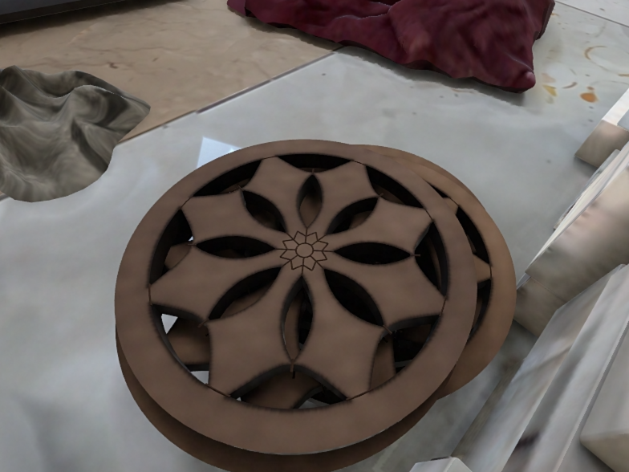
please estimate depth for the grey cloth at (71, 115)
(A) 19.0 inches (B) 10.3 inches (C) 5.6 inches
(B)
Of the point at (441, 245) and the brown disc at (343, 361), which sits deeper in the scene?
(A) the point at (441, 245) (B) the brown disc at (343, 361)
(A)
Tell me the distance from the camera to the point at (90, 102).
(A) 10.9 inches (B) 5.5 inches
(A)
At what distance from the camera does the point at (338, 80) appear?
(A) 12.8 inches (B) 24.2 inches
(A)
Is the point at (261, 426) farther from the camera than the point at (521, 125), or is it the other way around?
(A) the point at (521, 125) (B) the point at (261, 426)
(A)
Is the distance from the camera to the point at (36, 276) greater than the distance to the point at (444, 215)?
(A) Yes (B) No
(A)
